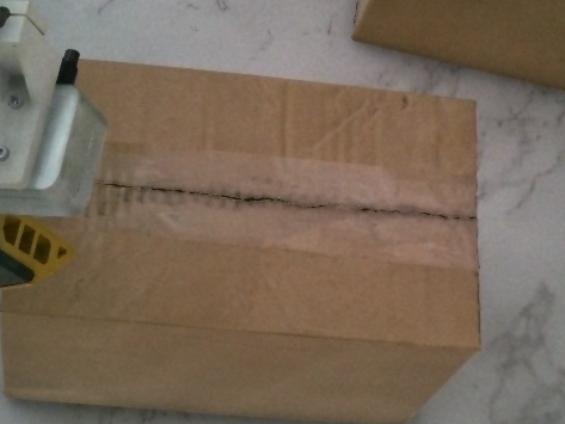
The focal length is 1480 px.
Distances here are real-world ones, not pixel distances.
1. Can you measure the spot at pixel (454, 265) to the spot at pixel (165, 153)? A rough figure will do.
15cm
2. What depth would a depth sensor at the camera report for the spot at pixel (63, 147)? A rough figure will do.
51cm
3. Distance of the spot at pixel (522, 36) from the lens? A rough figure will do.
91cm
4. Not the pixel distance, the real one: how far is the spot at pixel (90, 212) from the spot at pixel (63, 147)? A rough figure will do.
20cm
